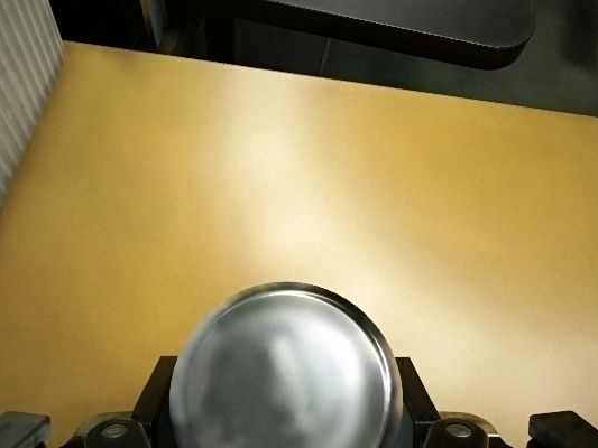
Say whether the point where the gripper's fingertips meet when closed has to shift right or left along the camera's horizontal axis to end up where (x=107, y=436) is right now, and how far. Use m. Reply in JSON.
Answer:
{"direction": "left", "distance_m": 0.035}

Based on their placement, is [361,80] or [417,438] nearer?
[417,438]

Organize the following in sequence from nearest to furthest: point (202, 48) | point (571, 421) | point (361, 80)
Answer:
point (571, 421) < point (202, 48) < point (361, 80)

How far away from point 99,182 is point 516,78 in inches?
45.80

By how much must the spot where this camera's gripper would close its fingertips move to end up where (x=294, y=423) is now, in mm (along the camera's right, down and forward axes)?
(3, -4, -46)

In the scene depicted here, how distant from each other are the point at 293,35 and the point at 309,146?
0.892 meters

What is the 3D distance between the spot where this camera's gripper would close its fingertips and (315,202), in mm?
105

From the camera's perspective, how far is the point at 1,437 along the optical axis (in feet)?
0.364

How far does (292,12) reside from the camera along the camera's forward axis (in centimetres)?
28.7

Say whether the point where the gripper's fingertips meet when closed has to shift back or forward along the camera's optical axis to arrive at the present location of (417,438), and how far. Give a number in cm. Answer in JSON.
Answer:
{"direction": "back", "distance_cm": 4.2}

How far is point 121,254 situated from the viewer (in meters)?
0.244

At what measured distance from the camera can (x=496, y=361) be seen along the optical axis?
0.236 metres

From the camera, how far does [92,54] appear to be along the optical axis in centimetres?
28.4

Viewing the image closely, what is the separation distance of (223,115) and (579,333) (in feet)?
0.593

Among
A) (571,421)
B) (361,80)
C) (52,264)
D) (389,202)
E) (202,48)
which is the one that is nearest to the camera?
(571,421)

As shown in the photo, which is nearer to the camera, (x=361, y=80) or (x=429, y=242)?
(x=429, y=242)

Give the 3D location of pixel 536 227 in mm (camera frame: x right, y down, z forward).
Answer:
(105, 2, 262)

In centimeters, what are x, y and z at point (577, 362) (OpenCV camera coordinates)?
(11.2, 5.6, 23.8)

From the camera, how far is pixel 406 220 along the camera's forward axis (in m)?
0.259

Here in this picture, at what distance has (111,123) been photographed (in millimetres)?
269

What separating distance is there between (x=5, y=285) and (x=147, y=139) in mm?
87

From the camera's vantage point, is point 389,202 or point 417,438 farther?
point 389,202

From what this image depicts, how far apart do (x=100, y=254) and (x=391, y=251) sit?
0.402 feet

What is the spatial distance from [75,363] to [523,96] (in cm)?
118.6

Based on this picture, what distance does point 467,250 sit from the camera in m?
0.255

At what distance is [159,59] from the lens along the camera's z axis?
286 millimetres

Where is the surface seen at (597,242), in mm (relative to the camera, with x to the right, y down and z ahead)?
(131, 8, 261)
